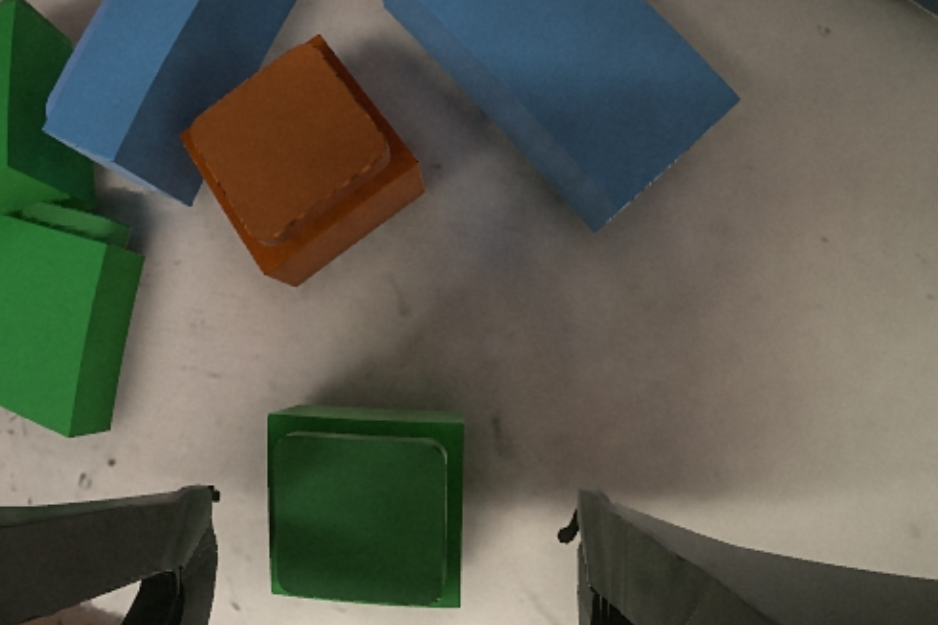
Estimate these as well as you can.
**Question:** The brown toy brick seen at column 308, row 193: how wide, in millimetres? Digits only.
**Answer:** 31

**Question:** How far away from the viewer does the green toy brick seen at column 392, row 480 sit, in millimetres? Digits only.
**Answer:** 84

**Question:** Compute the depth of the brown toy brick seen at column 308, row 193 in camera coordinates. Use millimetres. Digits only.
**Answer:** 91

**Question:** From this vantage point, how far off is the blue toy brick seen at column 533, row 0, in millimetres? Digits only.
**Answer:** 98

